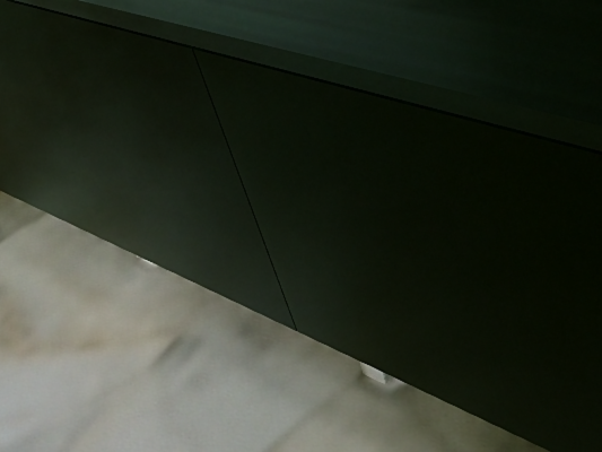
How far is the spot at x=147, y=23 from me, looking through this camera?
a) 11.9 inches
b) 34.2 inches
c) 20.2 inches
c) 20.2 inches
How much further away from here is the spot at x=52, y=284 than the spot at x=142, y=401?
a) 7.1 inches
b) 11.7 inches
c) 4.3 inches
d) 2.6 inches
a) 7.1 inches
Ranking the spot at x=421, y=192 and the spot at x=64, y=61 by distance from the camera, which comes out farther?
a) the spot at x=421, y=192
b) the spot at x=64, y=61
b) the spot at x=64, y=61
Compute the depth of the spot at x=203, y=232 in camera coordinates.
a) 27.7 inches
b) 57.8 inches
a) 27.7 inches
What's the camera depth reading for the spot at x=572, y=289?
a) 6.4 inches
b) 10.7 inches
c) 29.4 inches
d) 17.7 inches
d) 17.7 inches
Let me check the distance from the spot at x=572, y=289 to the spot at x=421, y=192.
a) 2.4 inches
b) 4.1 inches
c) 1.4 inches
b) 4.1 inches
